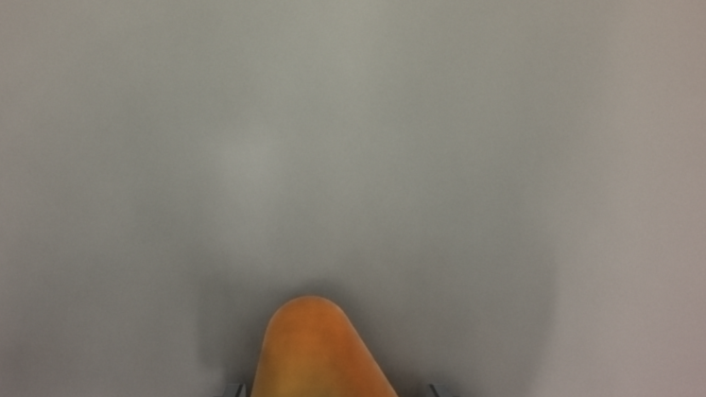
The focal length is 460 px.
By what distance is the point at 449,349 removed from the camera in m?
0.204

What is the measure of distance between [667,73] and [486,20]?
0.081m

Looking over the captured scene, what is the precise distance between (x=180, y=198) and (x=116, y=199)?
0.027 m

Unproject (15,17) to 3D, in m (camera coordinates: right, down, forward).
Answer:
(-0.143, -0.077, 0.180)

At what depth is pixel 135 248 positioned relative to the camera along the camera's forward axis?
0.626 ft

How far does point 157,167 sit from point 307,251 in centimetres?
7.3

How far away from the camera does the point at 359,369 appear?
0.511ft

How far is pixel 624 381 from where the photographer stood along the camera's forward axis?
8.30 inches

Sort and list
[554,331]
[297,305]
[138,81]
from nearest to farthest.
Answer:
[297,305], [138,81], [554,331]

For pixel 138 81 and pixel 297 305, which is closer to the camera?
pixel 297 305

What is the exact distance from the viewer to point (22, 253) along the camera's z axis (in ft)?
0.614

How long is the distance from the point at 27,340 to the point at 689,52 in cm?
30.7

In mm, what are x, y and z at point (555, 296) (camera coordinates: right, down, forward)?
(85, 41, 206)

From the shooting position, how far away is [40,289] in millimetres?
189

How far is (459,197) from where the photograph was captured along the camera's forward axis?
20.0 centimetres

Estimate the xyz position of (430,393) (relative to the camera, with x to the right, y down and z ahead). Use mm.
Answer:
(30, 77, 191)

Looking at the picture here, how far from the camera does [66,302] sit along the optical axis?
190 mm

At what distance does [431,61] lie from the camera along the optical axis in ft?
0.640

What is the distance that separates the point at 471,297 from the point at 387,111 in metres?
0.087

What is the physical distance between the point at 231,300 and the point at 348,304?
50mm

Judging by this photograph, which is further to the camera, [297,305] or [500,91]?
[500,91]

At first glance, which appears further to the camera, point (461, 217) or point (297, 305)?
point (461, 217)

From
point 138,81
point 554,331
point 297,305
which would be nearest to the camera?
point 297,305
